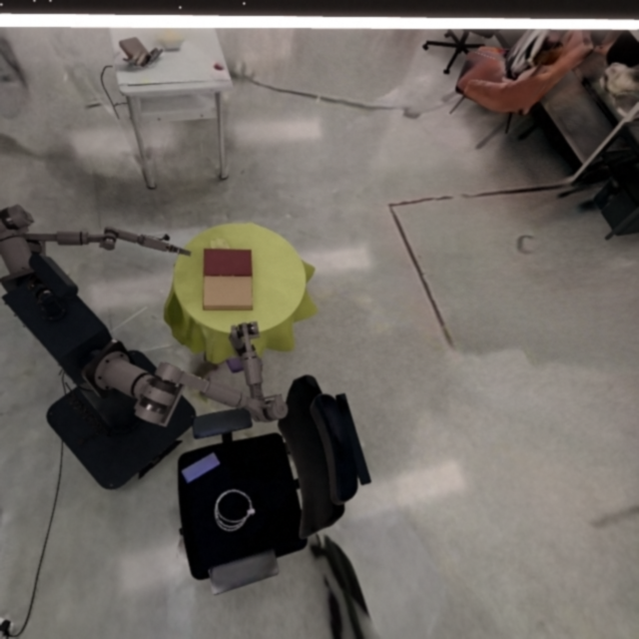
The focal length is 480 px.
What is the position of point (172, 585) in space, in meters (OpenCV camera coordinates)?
(-0.687, 1.241, 2.223)

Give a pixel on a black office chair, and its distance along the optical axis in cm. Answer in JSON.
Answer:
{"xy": [282, 519], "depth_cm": 199.7}

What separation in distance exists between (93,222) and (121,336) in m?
0.859

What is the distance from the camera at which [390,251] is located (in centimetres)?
336.8

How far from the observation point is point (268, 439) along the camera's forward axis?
214.2 centimetres

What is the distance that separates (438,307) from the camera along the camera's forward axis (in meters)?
3.213

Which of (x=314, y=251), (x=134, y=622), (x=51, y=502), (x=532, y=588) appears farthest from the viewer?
(x=314, y=251)

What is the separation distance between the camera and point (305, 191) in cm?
349.6

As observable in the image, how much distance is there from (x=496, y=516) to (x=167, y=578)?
1737 millimetres

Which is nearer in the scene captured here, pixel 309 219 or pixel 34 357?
pixel 34 357

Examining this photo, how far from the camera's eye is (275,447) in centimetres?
213.1

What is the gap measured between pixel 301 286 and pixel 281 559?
134.8 centimetres

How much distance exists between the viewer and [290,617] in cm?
224.2

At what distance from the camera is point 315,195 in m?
3.494

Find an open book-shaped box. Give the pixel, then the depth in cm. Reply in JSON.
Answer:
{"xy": [223, 294], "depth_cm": 212.4}

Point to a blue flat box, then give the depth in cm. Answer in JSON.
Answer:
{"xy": [190, 476], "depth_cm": 200.0}

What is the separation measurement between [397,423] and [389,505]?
45.6cm

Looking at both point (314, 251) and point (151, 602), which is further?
point (314, 251)

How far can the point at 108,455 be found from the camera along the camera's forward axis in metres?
2.202

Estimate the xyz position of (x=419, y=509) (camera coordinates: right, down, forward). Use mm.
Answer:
(541, 1026, 2571)
